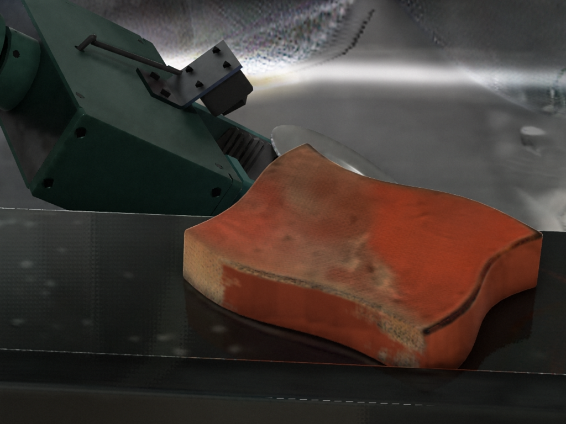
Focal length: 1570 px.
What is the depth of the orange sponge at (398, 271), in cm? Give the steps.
Actual size ≈ 10.7 cm
Opposite edges: (223, 211), (494, 304)
Size in pixels = √((494 - 223)² + (304 - 211)²) = 287 px
Distance from the camera = focal length × actual size / size in pixels = 1570 × 10.7 / 287 = 58.5 cm
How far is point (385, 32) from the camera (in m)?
0.95
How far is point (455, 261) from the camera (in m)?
0.56
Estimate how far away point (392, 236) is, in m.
0.58
